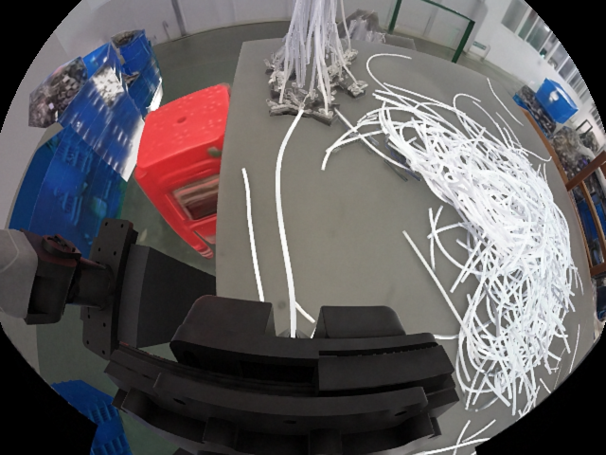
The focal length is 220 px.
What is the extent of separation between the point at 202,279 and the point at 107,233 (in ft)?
0.736

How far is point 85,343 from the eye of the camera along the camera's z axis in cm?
16.8

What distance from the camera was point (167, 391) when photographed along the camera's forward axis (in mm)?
24

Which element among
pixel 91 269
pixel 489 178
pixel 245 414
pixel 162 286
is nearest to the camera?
pixel 245 414

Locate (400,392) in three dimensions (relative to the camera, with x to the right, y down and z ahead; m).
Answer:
(0.017, 0.029, 0.028)

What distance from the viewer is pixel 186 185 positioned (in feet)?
1.681

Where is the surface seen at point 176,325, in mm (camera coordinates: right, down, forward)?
(-216, 167, 304)

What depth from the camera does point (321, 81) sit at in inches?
10.53

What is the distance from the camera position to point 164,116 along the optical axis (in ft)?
1.581

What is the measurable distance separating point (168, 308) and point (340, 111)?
0.418 metres

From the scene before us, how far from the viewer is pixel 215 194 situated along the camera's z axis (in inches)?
23.86

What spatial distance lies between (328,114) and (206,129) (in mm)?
315

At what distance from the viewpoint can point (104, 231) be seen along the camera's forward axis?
0.228 metres

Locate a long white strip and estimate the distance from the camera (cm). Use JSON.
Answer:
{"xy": [282, 235], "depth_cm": 17.7}

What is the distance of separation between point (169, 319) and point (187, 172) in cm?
34.7

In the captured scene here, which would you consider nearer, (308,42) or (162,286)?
(308,42)

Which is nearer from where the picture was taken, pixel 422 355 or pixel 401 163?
pixel 422 355

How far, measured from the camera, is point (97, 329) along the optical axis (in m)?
0.179
